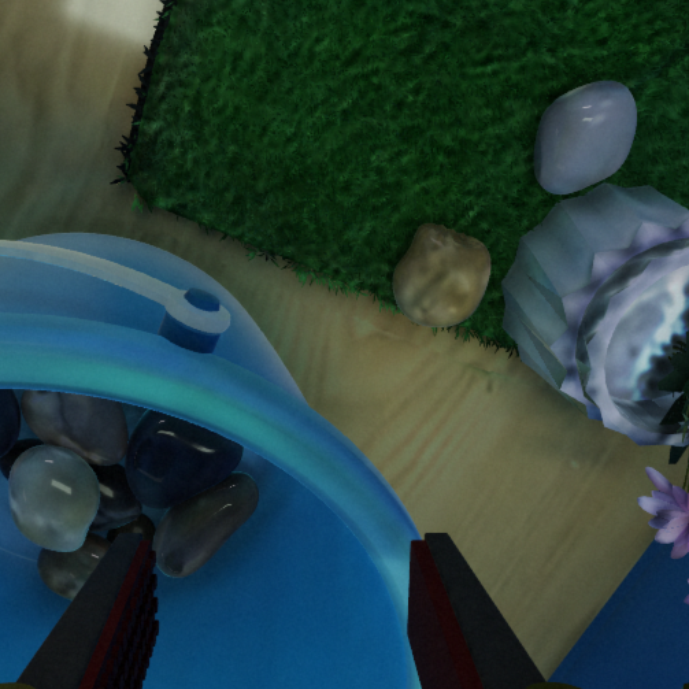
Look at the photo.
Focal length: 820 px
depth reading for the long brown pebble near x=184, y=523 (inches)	13.9
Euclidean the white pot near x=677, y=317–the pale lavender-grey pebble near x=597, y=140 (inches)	3.0
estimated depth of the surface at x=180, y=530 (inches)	13.9
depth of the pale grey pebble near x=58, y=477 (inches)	12.6
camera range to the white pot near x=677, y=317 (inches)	13.0
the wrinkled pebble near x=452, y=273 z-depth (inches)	13.1
